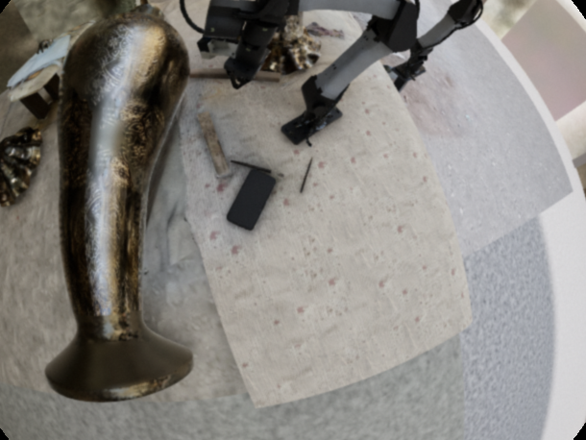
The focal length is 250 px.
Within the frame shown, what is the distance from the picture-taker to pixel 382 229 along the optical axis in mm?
641

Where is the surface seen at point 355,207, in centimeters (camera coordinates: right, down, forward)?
(16.8, -3.2, 64.3)

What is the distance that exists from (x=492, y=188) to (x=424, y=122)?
718 millimetres

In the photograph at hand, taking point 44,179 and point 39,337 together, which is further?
point 44,179

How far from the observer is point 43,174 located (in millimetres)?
530

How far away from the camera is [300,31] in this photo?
655 mm

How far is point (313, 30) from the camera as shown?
81.9 centimetres

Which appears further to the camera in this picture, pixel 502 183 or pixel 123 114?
pixel 502 183

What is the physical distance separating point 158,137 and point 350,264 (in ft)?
1.767

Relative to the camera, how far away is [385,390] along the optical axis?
531 mm

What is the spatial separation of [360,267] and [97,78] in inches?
28.73

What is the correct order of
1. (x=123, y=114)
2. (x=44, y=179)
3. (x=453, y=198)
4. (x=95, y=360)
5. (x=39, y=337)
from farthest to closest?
(x=453, y=198), (x=44, y=179), (x=39, y=337), (x=123, y=114), (x=95, y=360)

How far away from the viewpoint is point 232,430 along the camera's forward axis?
1.454 ft

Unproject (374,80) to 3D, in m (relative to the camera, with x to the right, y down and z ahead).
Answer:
(0.310, -0.533, 0.800)

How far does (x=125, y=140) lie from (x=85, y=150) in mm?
79

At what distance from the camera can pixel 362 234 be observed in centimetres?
62.7

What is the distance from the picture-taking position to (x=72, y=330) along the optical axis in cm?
44.7
